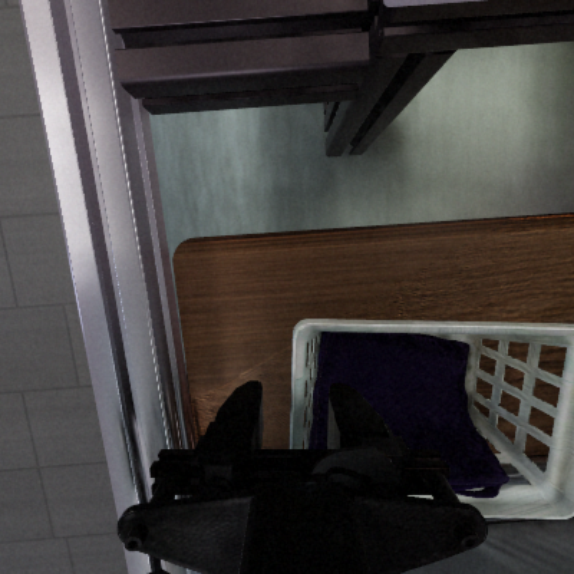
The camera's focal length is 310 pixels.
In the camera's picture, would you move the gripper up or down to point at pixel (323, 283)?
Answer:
Up.
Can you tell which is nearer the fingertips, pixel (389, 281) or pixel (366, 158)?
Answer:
Pixel (389, 281).
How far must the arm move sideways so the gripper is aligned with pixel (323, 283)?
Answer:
19 mm right.
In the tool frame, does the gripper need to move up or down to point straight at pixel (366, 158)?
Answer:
Up.
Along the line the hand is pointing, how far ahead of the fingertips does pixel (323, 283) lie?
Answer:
61 mm.
